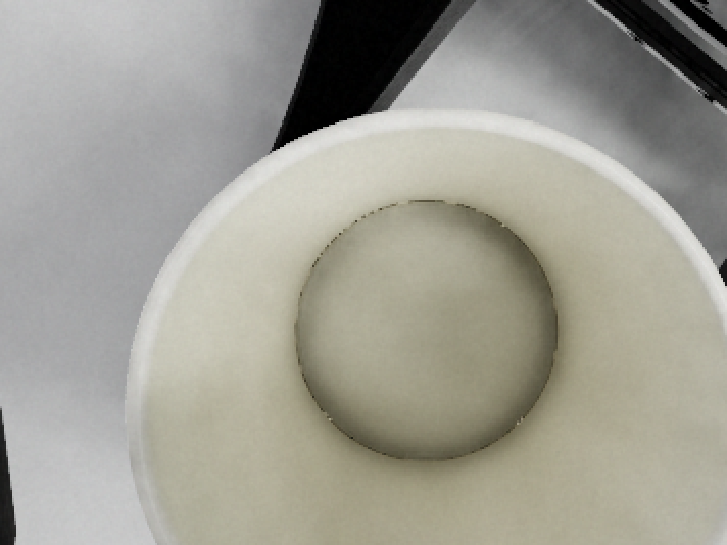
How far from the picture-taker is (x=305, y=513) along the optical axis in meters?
0.17

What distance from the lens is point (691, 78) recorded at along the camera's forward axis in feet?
0.56

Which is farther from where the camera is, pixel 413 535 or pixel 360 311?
pixel 360 311

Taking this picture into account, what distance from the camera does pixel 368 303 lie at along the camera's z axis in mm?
208

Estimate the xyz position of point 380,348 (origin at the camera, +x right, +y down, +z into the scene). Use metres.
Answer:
(0.003, 0.014, 0.208)

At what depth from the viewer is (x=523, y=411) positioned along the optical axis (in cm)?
21.0

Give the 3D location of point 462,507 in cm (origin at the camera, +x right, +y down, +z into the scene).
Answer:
(1.7, 4.1, 19.1)

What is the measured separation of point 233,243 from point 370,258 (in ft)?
0.21

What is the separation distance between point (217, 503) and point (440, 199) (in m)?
0.08

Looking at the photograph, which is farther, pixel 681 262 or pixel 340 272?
pixel 340 272

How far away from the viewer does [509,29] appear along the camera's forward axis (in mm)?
215

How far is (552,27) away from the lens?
21.5cm

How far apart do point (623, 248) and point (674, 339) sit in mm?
15

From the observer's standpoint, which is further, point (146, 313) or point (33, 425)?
point (33, 425)

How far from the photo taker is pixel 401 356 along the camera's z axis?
0.21m

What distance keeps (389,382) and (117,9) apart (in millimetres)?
91

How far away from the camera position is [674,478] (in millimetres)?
149
